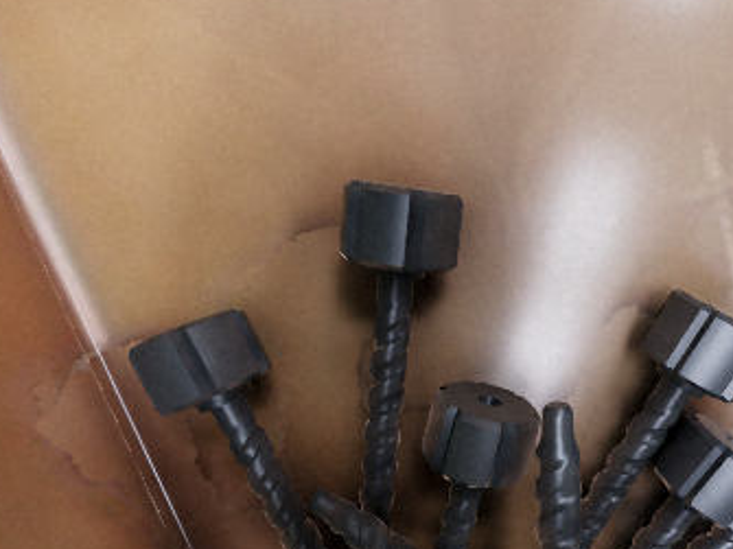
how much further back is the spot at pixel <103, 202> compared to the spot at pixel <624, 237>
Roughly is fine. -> 0.03 m
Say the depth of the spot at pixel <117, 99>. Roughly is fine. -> 0.15 m
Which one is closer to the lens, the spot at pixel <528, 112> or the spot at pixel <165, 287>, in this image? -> the spot at pixel <528, 112>
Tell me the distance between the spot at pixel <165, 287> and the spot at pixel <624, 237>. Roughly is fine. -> 0.11 m
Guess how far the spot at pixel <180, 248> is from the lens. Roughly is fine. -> 0.15 m
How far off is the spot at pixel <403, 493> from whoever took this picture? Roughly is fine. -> 0.14 m
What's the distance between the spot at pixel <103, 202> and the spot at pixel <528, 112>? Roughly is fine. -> 0.10 m
